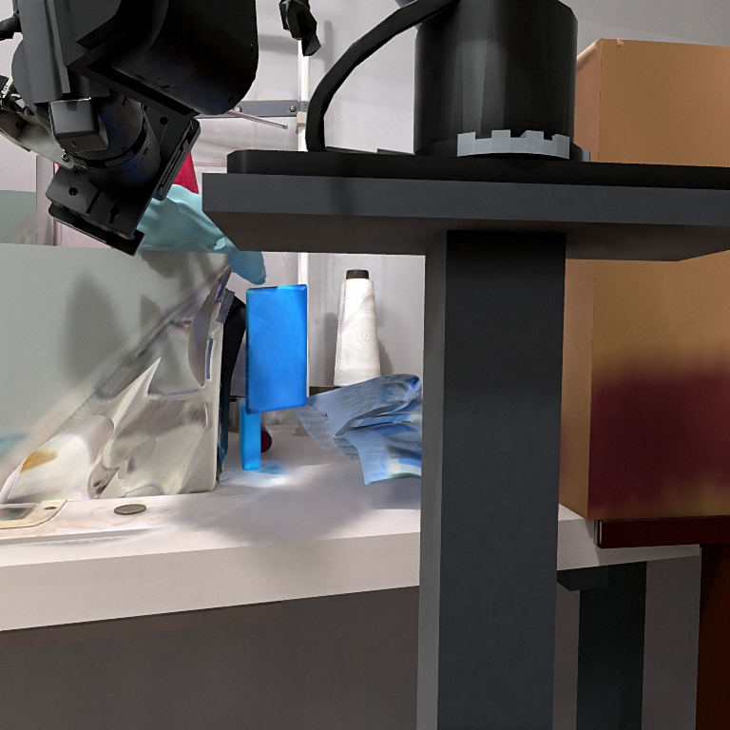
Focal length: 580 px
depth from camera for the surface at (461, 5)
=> ~8.0 inches
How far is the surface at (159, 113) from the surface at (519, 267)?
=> ~12.9 inches
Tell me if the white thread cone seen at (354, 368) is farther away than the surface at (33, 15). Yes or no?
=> Yes
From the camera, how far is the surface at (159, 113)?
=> ~16.6 inches
